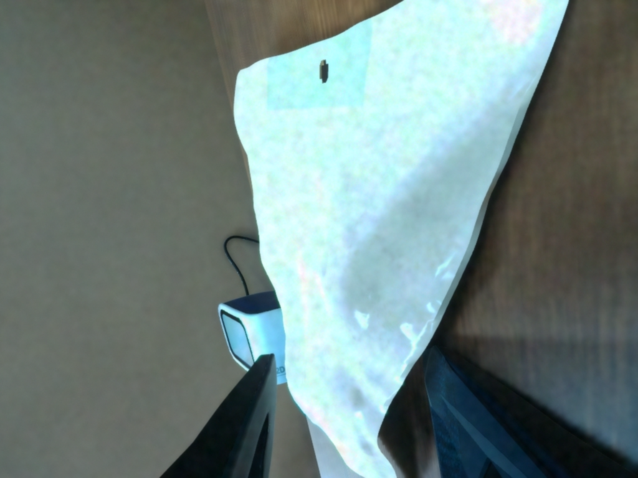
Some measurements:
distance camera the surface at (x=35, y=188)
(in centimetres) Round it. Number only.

35

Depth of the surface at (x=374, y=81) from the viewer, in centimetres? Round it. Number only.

7

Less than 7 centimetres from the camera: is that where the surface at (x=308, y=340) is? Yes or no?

no

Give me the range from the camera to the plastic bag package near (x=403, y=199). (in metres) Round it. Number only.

0.07

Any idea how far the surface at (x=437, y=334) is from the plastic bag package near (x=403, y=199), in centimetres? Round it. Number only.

5

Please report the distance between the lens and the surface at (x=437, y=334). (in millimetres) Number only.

90

